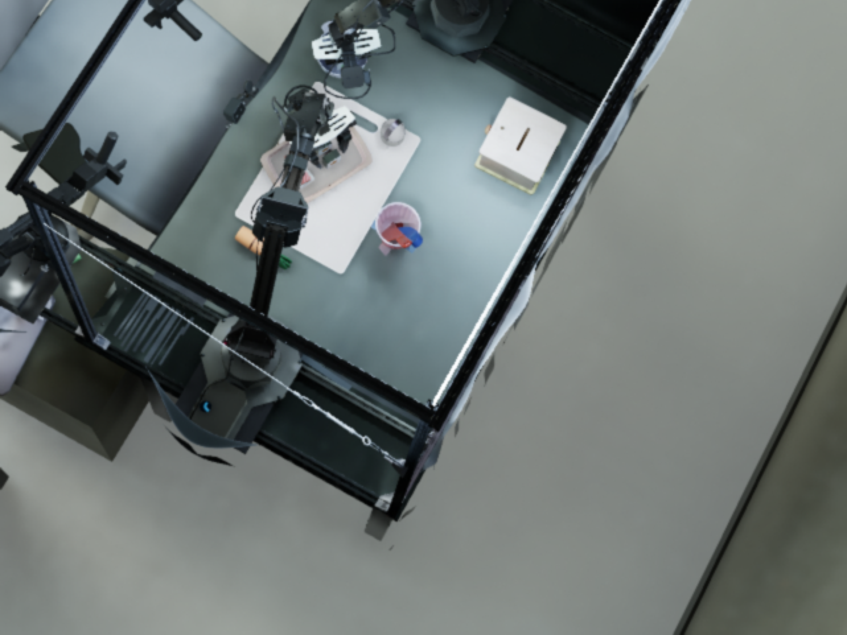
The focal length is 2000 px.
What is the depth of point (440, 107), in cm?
458.2
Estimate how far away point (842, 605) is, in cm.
347.5
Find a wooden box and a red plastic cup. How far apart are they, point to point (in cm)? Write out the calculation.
Wooden box: pixel (525, 149), depth ≈ 445.9 cm
Red plastic cup: pixel (391, 211), depth ≈ 443.6 cm
Difference in the image plane ≈ 32.6 cm
Depth difference = 445.9 − 443.6 = 2.3 cm
Total distance = √(difference in the image plane² + depth difference²) = √(32.6² + 2.3²) = 32.7 cm
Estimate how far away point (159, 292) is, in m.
4.382
